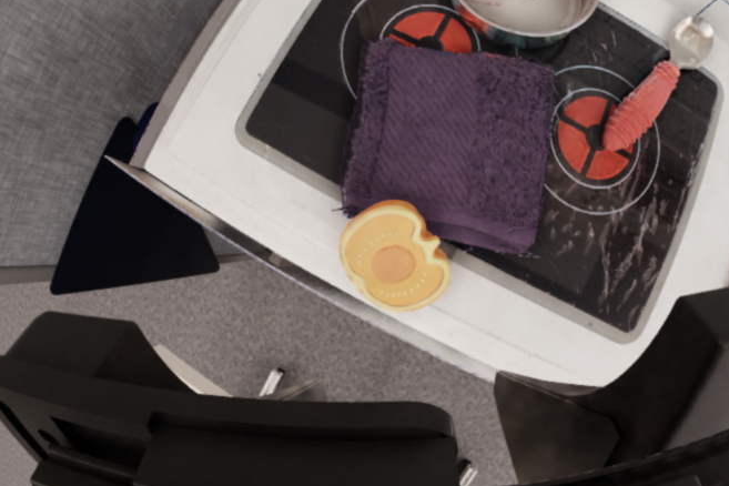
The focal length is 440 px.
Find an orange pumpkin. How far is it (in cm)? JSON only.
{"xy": [405, 254], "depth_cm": 21.1}
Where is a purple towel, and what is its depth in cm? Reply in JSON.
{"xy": [469, 147], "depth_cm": 23.4}
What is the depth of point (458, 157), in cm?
23.4
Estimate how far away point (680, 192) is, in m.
0.239
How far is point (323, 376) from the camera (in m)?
0.847
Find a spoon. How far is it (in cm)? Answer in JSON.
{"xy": [687, 44], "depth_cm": 25.0}
